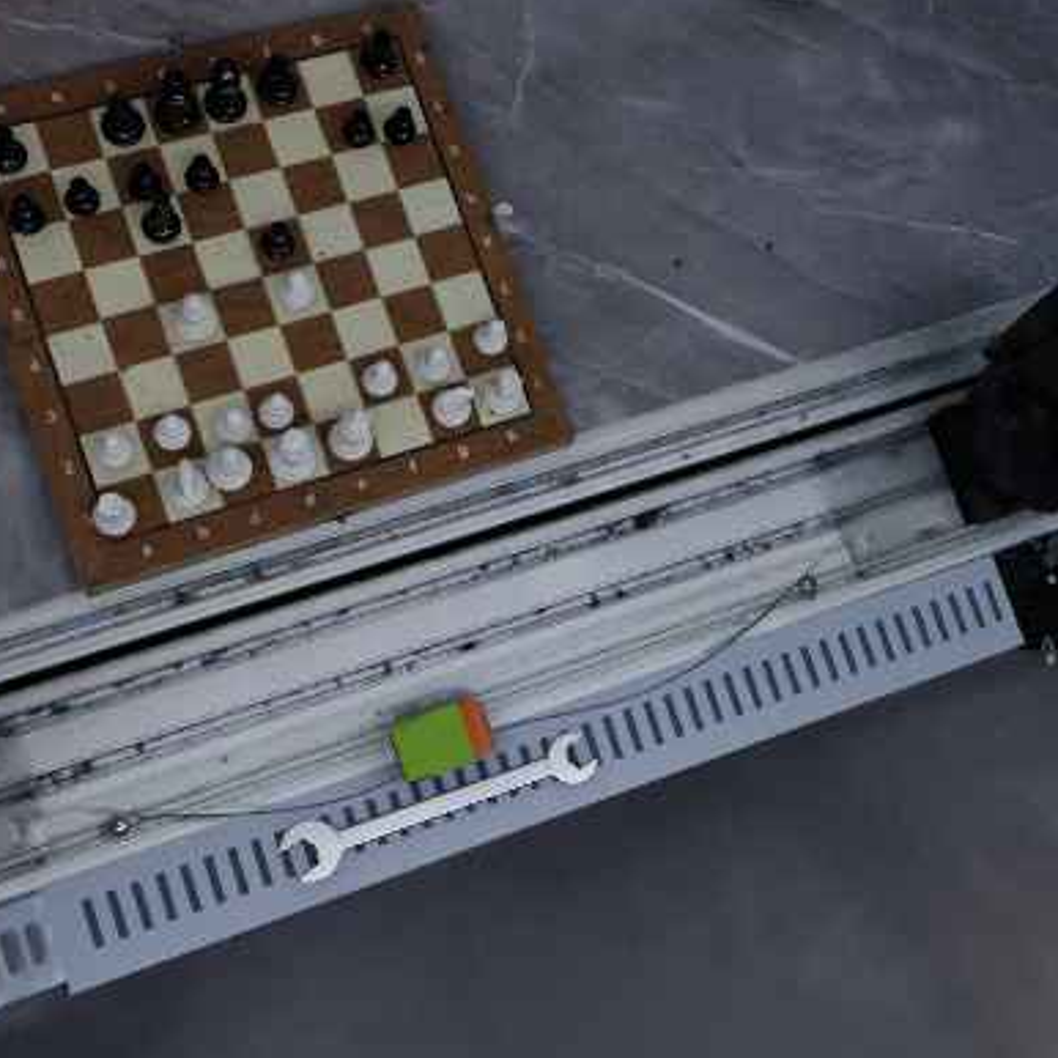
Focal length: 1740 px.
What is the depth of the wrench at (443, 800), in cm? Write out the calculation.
Real span ≈ 12.4 cm
Opposite edges: (315, 849), (566, 755)
Span in the image = √((566 − 315)² + (849 − 755)²) = 268 px
Depth = focal length × real span / span in the image = 1740 × 12.4 / 268 = 80.5 cm
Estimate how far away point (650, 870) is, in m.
0.850
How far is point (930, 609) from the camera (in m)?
0.906
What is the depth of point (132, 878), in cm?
77.9
